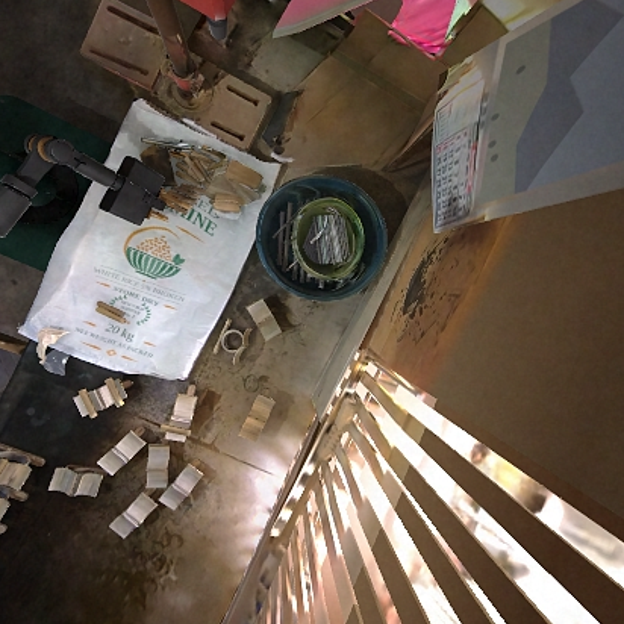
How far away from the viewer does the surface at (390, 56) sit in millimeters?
1079 mm

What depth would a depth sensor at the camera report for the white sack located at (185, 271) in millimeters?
1094 mm

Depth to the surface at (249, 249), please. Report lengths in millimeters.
1098 mm

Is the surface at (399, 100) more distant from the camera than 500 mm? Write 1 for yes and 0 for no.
1

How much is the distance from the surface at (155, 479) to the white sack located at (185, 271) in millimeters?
556 mm

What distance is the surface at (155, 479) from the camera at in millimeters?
1073 mm

